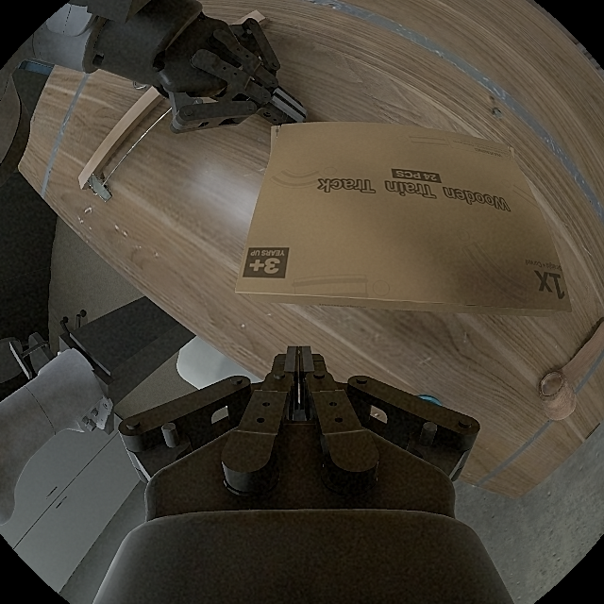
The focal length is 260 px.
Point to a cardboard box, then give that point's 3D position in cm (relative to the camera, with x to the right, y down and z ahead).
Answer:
[377,191], at (4.2, -6.2, 13.4)

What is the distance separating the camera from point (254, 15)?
174 millimetres

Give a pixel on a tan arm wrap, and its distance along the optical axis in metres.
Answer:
(559, 383), 0.239 metres

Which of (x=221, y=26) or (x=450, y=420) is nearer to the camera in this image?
(x=450, y=420)

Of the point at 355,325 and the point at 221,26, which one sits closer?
the point at 221,26

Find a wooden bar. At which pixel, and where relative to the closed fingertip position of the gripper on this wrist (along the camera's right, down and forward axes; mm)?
(85, 176), offset (-328, -228, 119)

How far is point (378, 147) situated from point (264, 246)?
10.4cm

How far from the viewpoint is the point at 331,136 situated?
0.16 metres

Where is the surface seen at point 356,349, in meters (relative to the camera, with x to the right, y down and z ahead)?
(0.063, 0.055, 0.295)

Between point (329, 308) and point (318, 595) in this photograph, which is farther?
point (329, 308)

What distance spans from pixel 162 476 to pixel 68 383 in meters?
0.50

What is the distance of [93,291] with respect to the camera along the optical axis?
1.44 m

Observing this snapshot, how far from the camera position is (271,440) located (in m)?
0.06

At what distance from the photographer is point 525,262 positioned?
10.8 centimetres

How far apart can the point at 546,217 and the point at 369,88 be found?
9.97 inches

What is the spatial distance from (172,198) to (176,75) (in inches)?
7.29

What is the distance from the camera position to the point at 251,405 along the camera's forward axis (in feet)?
0.27

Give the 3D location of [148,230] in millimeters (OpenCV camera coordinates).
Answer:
(-201, -93, 294)

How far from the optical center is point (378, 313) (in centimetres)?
27.8

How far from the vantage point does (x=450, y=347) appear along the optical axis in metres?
0.27
